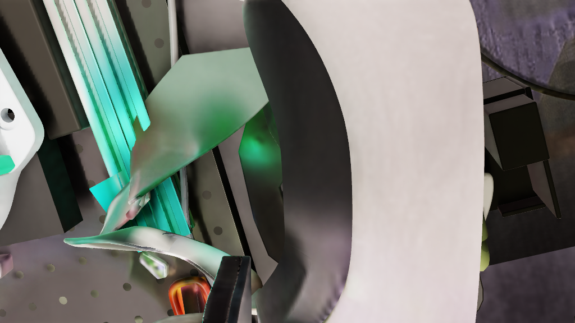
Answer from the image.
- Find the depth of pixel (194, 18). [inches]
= 15.4
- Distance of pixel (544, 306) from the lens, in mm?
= 1272
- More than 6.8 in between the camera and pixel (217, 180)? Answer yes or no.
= Yes
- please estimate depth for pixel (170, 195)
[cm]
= 38.0
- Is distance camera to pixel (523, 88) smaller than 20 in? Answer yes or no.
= Yes
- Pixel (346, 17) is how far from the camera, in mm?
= 220
